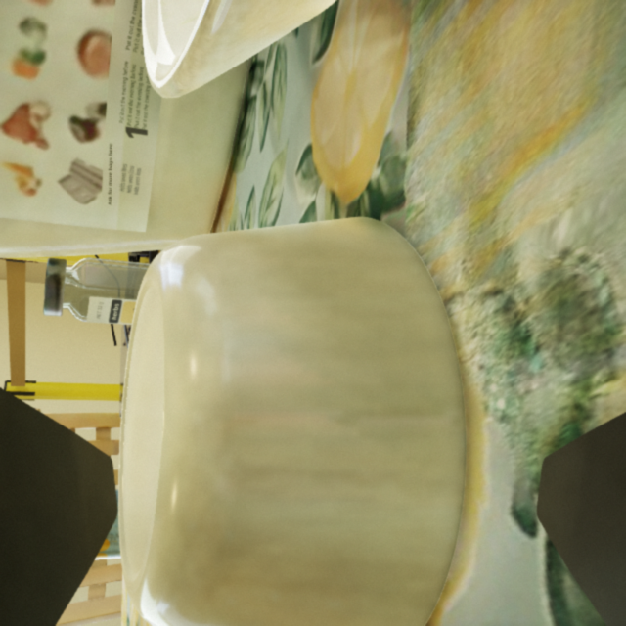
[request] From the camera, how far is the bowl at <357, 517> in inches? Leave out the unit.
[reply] 5.2
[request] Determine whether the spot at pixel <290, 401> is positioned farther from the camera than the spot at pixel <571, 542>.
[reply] yes
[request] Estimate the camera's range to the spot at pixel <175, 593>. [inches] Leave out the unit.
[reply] 5.4
